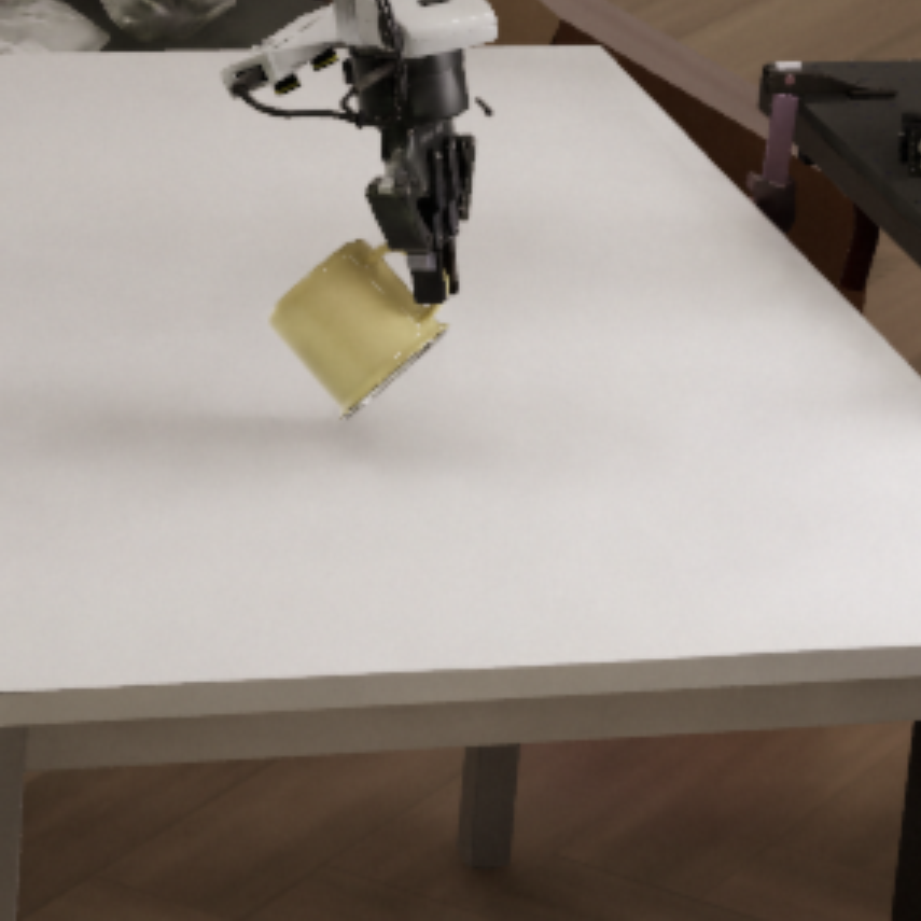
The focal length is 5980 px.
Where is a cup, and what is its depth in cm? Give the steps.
Position in the image: (360, 321)
Endpoints: (313, 271), (401, 374)
Span in pixels = √((401 − 313)² + (374 − 271)²) = 135 px
True span ≈ 8.9 cm
Distance from the camera = focal length × true span / span in pixels = 5980 × 8.9 / 135 = 394.2 cm
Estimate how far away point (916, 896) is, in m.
4.550
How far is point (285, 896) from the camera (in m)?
4.990
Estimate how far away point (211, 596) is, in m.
3.724
